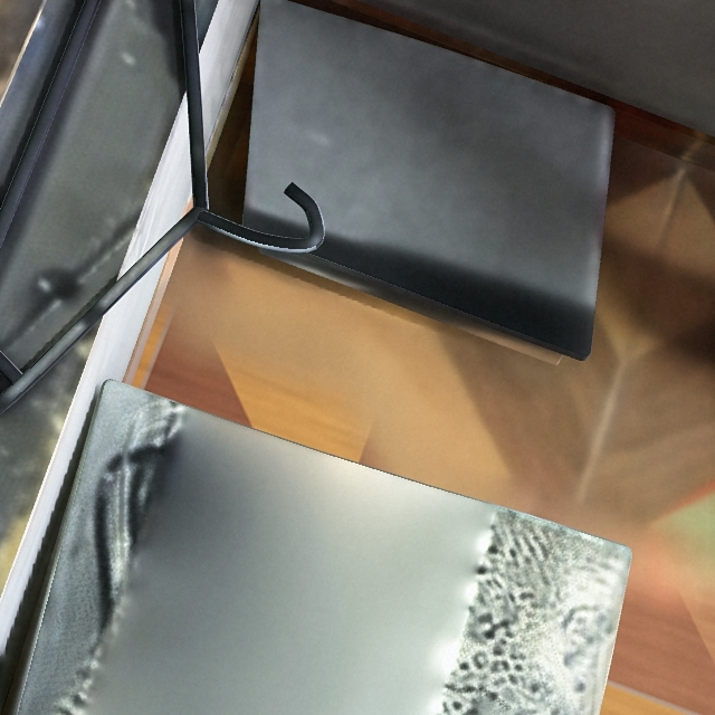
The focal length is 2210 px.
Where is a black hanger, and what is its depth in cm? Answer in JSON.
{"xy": [86, 322], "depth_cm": 154.2}
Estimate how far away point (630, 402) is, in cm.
223.3
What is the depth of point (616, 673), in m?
2.17
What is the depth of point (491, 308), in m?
2.13
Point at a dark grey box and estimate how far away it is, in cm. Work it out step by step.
Position in the image: (459, 137)
Endpoints: (251, 111), (603, 236)
Size in pixels = √((603 - 251)² + (236 - 111)²) = 374 px
Physical size ≈ 36.5 cm
Distance = focal length · physical size / size in pixels = 2210 · 36.5 / 374 = 215.7 cm
